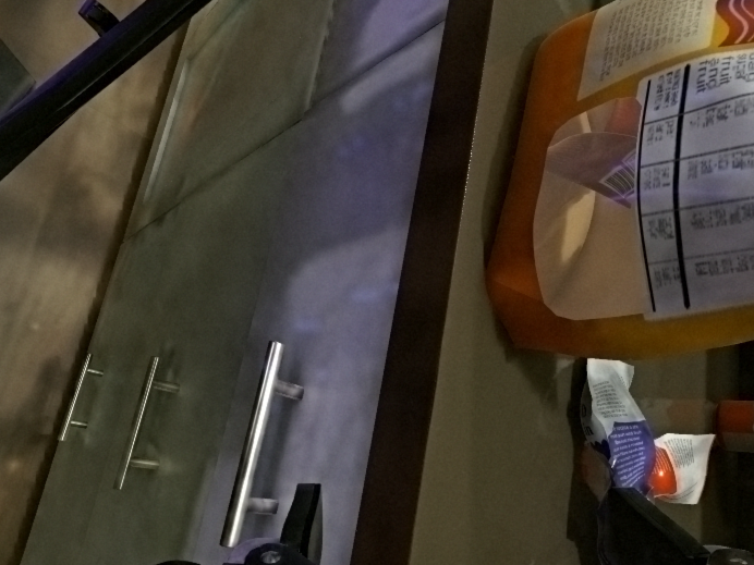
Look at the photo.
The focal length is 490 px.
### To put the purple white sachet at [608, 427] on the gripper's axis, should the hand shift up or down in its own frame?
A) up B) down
B) down

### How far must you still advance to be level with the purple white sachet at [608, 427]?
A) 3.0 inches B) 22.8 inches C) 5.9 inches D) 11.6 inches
C) 5.9 inches

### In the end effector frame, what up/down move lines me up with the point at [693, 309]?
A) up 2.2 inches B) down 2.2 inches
A) up 2.2 inches

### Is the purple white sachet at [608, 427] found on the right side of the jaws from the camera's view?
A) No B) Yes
B) Yes

